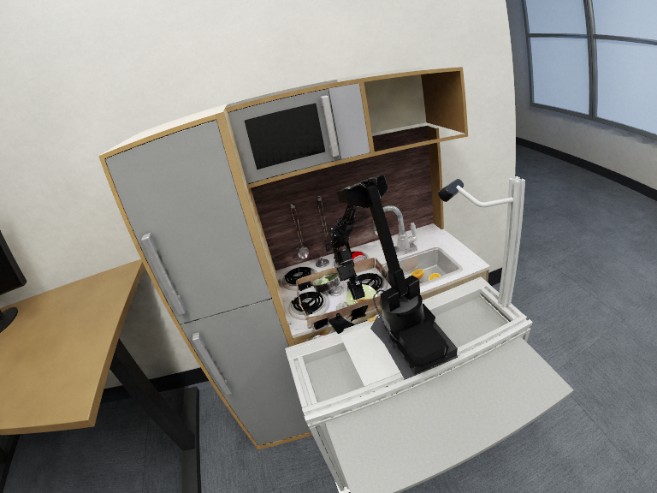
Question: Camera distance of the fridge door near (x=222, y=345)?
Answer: 90.4 cm

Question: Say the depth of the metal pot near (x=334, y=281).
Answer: 105.6 cm

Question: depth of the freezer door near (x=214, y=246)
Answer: 77.0 cm

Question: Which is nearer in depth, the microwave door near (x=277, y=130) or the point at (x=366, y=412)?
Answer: the point at (x=366, y=412)

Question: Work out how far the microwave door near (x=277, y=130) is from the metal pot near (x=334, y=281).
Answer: 48.9 cm

